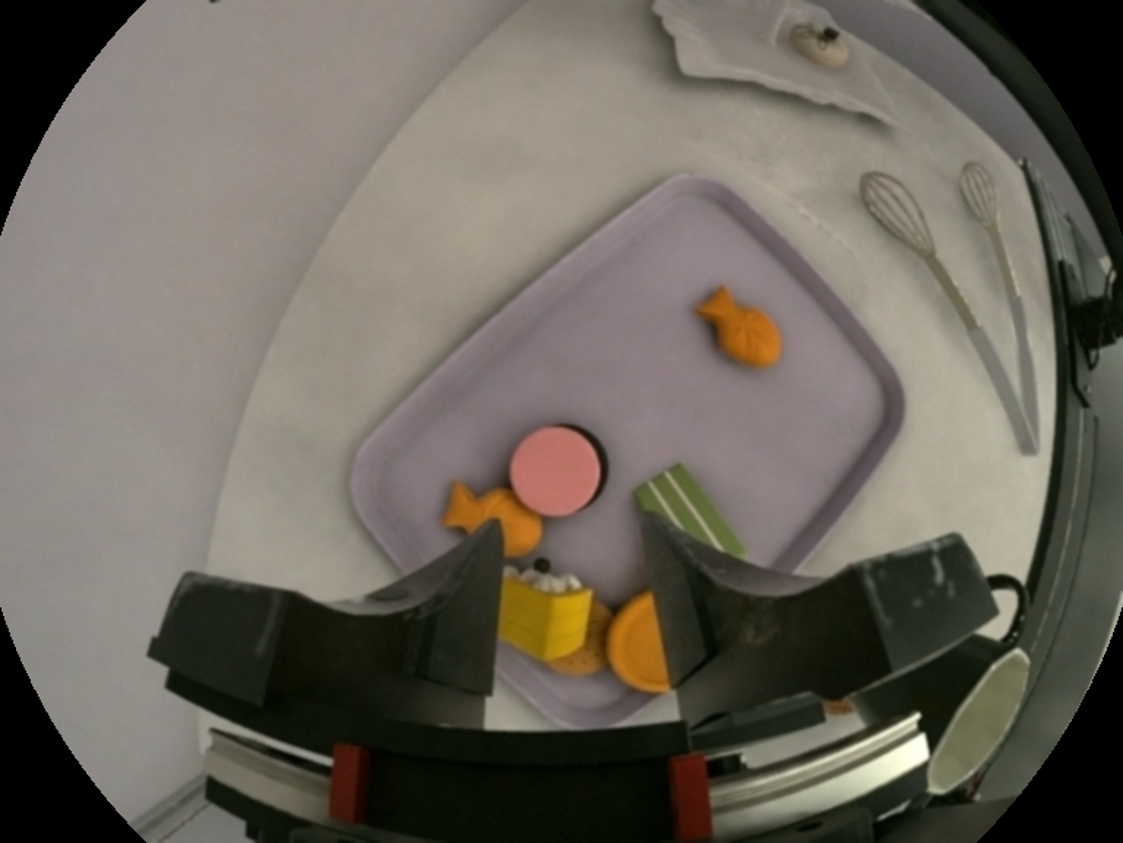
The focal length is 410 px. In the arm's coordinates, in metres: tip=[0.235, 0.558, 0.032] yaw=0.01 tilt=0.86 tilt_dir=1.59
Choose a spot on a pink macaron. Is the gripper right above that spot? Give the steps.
Pink macaron: pixel (546, 488)
Where the gripper would land: (573, 498)
Offset right in the image: about -0.013 m
Offset up in the image: about 0.006 m
Image right, in the arm's axes = (cos(yaw), sin(yaw)) = (cos(0.01), sin(0.01)) = (1.000, 0.010)
Image up, in the arm's axes = (-sin(yaw), cos(yaw)) = (-0.010, 1.000)
Move = offset right * image right + offset up * image up = -0.013 * (1.000, 0.010) + 0.006 * (-0.010, 1.000) = (-0.013, 0.006) m
New position = tip + move = (0.235, 0.558) + (-0.013, 0.006) = (0.222, 0.564) m
Length of the move = sqrt((-0.013)^2 + 0.006^2) = 0.014 m
Lined up (within 0.02 m)? 0.014 < 0.02, so yes
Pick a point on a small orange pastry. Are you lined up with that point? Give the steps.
Small orange pastry: pixel (752, 338)
Where the gripper would land: (573, 498)
Offset right in the image: about 0.106 m
Offset up in the image: about 0.078 m
Image right, in the arm's axes = (cos(yaw), sin(yaw)) = (cos(0.01), sin(0.01)) = (1.000, 0.010)
Image up, in the arm's axes = (-sin(yaw), cos(yaw)) = (-0.010, 1.000)
Move = offset right * image right + offset up * image up = 0.106 * (1.000, 0.010) + 0.078 * (-0.010, 1.000) = (0.105, 0.079) m
New position = tip + move = (0.235, 0.558) + (0.105, 0.079) = (0.340, 0.637) m
Length of the move = sqrt(0.105^2 + 0.079^2) = 0.131 m
Lined up (within 0.02 m)? 0.131 >= 0.02, so no
